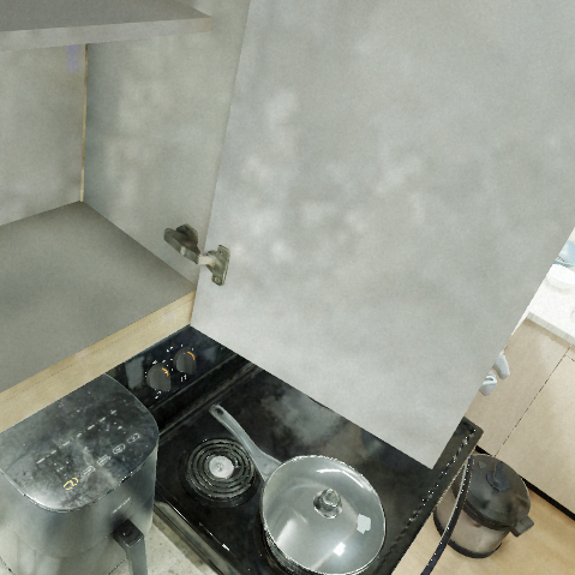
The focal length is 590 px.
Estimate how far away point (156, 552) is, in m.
1.197
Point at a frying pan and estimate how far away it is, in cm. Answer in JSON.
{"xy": [268, 463], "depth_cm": 127.5}
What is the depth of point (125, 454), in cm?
103.0
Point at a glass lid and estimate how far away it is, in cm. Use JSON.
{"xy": [329, 493], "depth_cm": 119.3}
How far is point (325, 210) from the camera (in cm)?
70.3
